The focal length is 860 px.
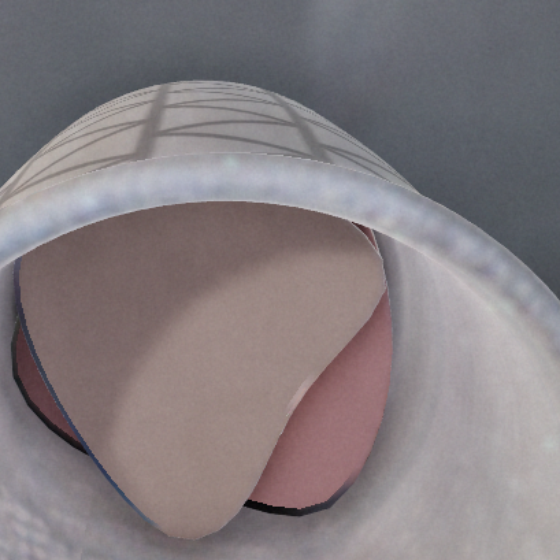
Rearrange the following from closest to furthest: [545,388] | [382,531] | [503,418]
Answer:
[545,388] → [503,418] → [382,531]

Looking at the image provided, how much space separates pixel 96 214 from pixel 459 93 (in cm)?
13.6

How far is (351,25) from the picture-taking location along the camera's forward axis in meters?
0.182

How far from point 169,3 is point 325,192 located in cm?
12.2

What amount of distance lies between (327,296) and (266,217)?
0.61 inches

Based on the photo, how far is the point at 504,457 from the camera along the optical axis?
0.105 m

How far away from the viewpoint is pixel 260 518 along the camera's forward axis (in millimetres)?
152

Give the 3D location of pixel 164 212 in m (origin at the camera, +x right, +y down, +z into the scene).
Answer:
(-0.018, -0.011, 0.136)

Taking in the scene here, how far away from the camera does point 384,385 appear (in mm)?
138

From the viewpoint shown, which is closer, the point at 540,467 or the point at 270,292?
the point at 540,467

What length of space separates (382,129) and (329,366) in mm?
69

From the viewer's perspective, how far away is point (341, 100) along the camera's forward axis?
0.186m

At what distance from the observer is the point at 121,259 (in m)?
0.138

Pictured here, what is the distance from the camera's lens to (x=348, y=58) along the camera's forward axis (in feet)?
0.603

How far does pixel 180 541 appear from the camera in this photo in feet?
0.481

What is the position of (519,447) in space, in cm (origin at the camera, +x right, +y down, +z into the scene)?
(2.7, 1.9, 9.9)

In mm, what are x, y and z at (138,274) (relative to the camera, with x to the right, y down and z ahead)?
(-23, -1, 138)

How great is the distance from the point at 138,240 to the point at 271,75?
0.062m

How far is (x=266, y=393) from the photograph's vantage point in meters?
0.137

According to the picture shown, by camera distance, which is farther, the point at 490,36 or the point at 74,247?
the point at 490,36

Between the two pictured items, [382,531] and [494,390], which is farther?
[382,531]

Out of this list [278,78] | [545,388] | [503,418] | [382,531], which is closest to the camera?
[545,388]

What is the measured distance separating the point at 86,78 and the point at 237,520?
0.312 feet
